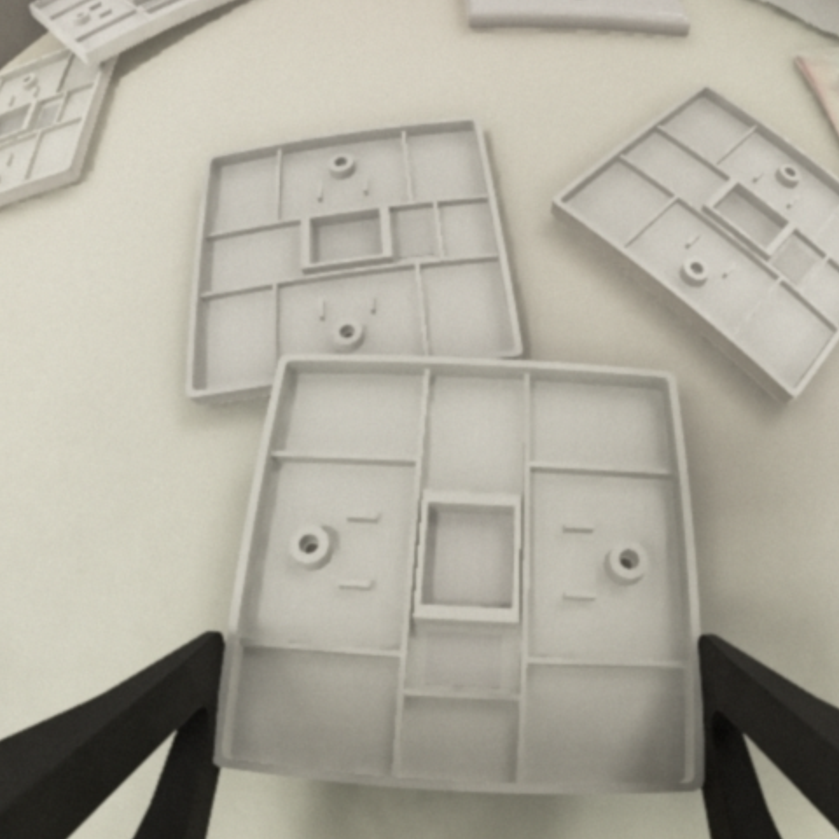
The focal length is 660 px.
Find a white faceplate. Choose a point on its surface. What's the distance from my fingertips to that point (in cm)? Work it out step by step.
Where the fingertips would meet: pixel (460, 663), depth ≈ 11.9 cm
White faceplate: pixel (429, 514), depth ≈ 13.1 cm
Forward = object depth - fingertip depth = 13.1 - 11.9 = 1.2 cm
Right of the fingertips ≈ -0.6 cm
Down from the fingertips ≈ -2.7 cm
Straight-line distance = √(forward² + right² + down²) = √(1.2² + (-0.6)² + (-2.7)²) = 3.0 cm
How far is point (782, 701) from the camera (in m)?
0.082
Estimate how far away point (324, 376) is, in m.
0.145
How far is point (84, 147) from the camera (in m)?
0.193
